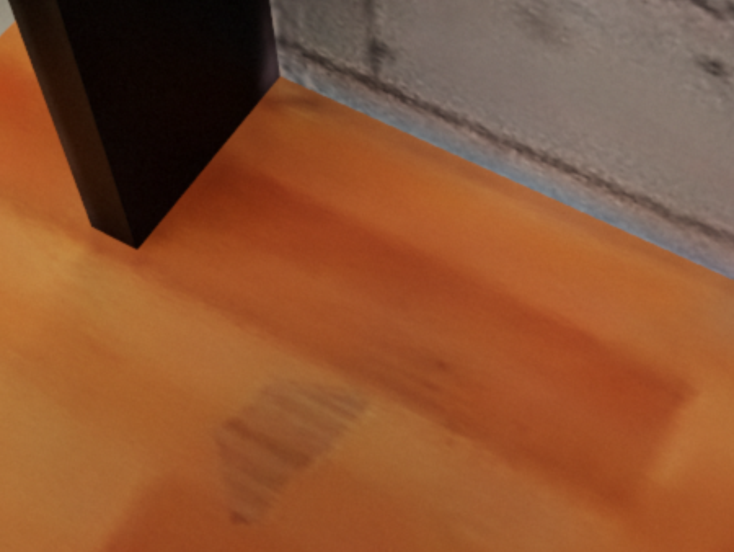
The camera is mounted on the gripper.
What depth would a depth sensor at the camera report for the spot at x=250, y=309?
The depth is 228 mm.
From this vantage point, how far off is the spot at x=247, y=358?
Roughly 223 mm.
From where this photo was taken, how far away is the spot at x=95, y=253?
That's 236 mm.
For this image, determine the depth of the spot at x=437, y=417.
I'd estimate 216 mm.
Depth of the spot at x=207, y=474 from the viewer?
About 213 mm.
